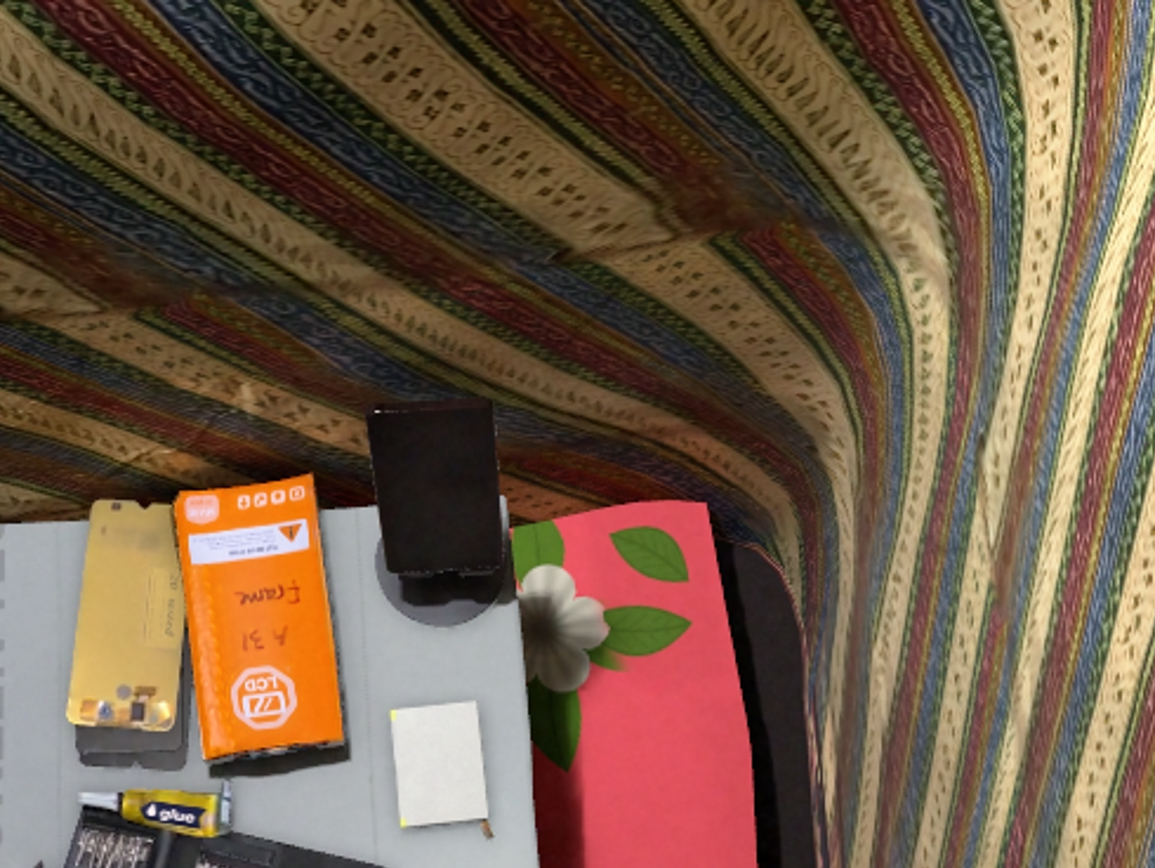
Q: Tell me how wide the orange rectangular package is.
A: 9 cm
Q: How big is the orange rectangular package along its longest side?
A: 17 cm
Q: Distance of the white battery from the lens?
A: 139 cm
